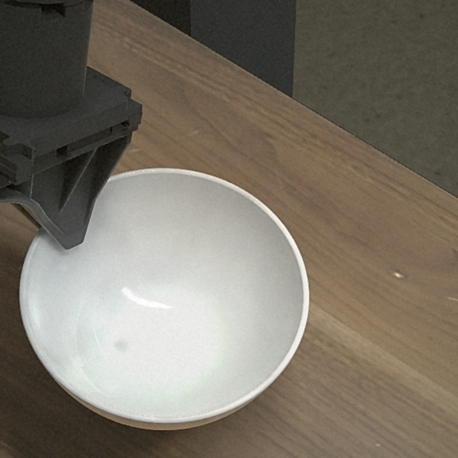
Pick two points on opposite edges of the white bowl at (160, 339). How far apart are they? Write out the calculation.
Real size ≈ 13.7 cm
Edge pixels: (55, 380), (277, 217)
Size in pixels = √((277 − 55)² + (380 − 217)²) = 275 px
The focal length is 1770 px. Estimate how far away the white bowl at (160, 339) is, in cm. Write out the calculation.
Distance from the camera = focal length × real size ÷ size in pixels = 1770 × 13.7 ÷ 275 = 88.2 cm
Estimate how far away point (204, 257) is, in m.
0.92
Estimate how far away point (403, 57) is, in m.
2.21
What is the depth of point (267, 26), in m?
1.47
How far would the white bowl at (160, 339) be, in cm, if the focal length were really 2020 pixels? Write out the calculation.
Distance from the camera = focal length × real size ÷ size in pixels = 2020 × 13.7 ÷ 275 = 100.6 cm
